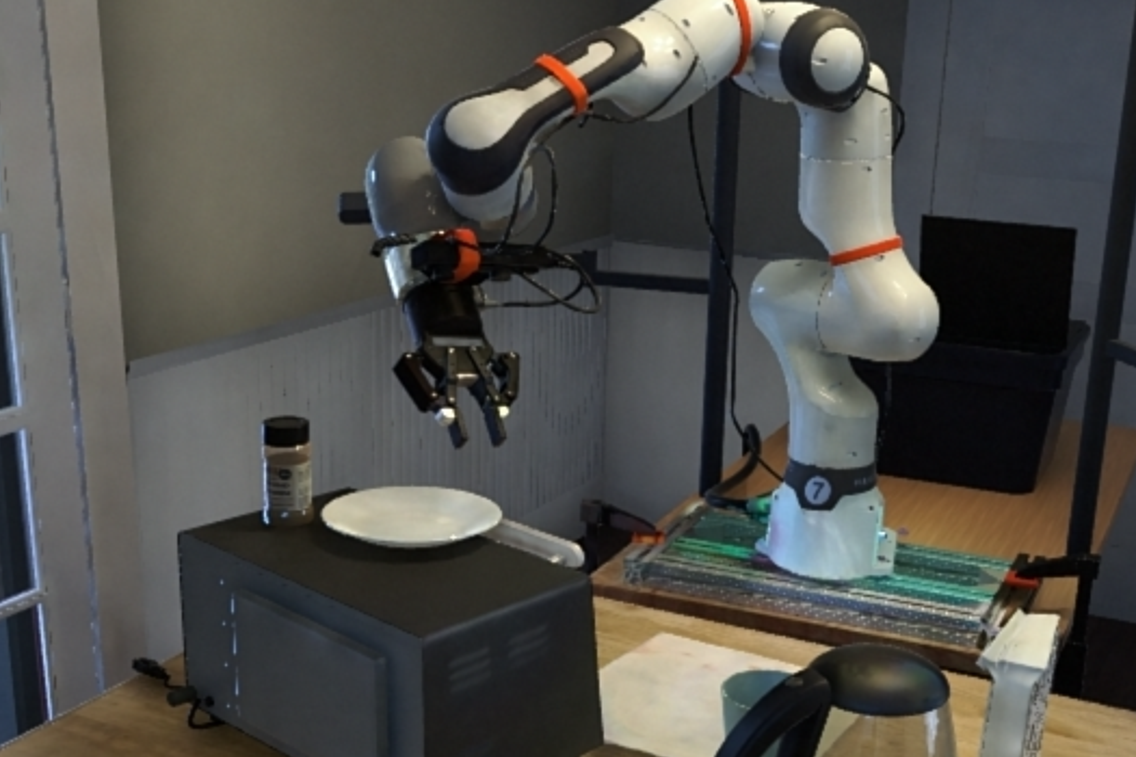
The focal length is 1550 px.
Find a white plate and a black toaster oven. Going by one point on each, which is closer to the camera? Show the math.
White plate: at (453, 520), depth ≈ 154.0 cm
Black toaster oven: at (472, 665), depth ≈ 132.9 cm
Depths: 132.9 < 154.0
Closer: black toaster oven
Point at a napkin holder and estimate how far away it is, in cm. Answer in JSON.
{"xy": [1007, 665], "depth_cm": 134.3}
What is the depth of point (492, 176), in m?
1.57
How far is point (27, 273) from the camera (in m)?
2.68
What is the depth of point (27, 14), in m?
2.59
